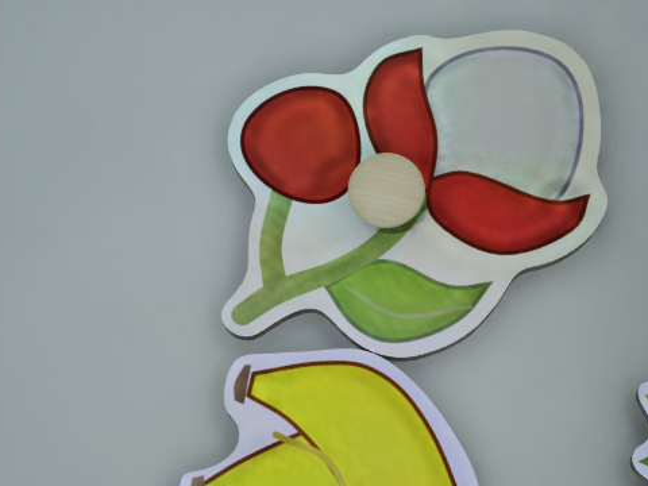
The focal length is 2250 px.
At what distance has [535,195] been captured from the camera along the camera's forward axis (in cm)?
38.9

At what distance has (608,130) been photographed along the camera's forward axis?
0.396 meters

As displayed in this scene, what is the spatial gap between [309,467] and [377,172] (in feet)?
0.168

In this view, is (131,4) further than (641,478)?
Yes

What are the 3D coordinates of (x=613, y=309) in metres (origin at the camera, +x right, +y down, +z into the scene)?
(0.050, 0.012, 0.388)

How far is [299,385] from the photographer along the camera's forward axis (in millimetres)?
382

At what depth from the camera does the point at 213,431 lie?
384 mm

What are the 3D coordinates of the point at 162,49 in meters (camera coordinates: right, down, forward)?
(-0.029, -0.035, 0.401)

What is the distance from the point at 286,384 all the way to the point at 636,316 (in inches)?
2.42

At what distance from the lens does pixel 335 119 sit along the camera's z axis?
0.393 m

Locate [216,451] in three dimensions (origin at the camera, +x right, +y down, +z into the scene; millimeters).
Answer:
(-18, 36, 383)

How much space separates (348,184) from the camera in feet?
1.253

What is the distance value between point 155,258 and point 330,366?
37 millimetres

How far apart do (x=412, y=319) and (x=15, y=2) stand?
3.65 inches

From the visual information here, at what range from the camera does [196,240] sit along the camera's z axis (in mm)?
393

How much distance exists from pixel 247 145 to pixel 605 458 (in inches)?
3.23

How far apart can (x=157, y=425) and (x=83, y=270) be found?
0.031 metres

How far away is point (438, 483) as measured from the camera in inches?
14.85

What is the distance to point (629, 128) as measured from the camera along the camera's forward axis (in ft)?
1.298
